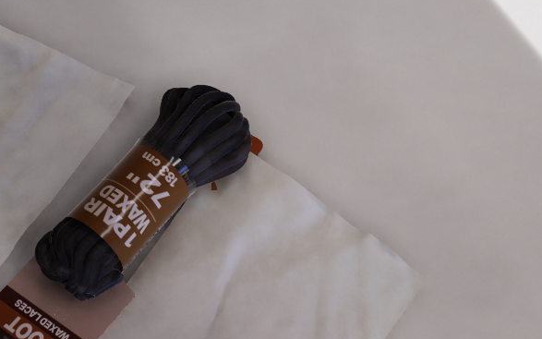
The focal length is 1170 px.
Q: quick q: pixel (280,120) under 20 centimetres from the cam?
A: No
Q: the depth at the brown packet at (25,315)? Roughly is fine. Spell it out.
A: Forty-six centimetres
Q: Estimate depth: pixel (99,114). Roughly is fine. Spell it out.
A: Fifty-one centimetres
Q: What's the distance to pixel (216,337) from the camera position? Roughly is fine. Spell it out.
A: Forty-five centimetres
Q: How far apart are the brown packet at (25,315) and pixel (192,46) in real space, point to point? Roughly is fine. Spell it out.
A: Fifteen centimetres
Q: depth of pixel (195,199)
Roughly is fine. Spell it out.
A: Forty-eight centimetres
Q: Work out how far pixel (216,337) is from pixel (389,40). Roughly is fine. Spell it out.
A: Sixteen centimetres
